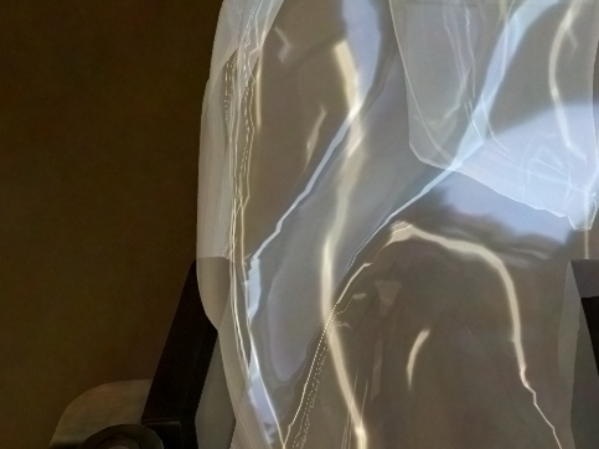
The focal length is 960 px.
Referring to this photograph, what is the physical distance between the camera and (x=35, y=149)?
172 mm

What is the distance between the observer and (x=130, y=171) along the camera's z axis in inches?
7.87

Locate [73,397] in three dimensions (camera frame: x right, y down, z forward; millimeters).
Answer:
(-43, 34, 194)

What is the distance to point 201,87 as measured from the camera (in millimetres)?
220

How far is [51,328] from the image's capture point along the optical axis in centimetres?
18.4

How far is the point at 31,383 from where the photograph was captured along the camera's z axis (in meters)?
0.182

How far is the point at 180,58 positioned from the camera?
0.690 feet

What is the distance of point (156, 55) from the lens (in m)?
0.202

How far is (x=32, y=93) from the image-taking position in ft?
0.555

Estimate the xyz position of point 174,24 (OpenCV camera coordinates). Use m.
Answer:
(-0.026, -0.042, 0.206)

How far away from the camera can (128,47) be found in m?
0.192
